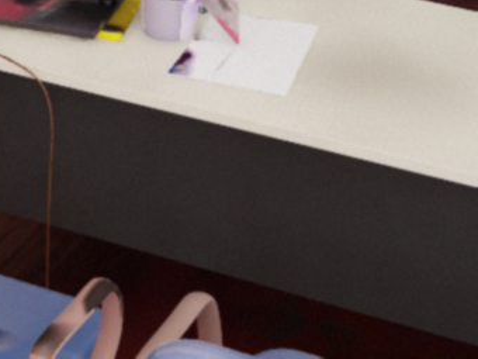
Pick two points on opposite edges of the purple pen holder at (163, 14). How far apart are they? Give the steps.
Physical size ≈ 11.0 cm
Edges: (142, 10), (197, 8)
Size in the image = √((197 - 142)² + (10 - 8)²) = 55 px
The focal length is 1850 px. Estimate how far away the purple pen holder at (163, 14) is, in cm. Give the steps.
Distance = focal length · physical size / size in the image = 1850 · 11.0 / 55 = 370.0 cm
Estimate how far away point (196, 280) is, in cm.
423.4
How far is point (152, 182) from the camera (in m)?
3.634
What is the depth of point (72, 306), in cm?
302.9
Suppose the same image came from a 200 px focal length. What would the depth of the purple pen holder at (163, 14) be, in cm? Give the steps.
Distance = focal length · physical size / size in the image = 200 · 11.0 / 55 = 40.0 cm
